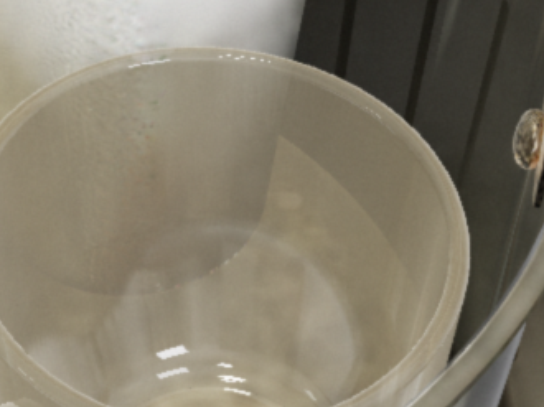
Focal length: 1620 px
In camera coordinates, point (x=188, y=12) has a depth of 26 cm.
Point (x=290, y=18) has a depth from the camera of 29 cm.
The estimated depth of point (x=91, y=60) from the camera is 27 cm.
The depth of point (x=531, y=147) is 23 cm.
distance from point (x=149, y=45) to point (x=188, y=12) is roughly 1 cm
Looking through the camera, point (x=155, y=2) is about 26 cm away.
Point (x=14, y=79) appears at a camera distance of 28 cm.
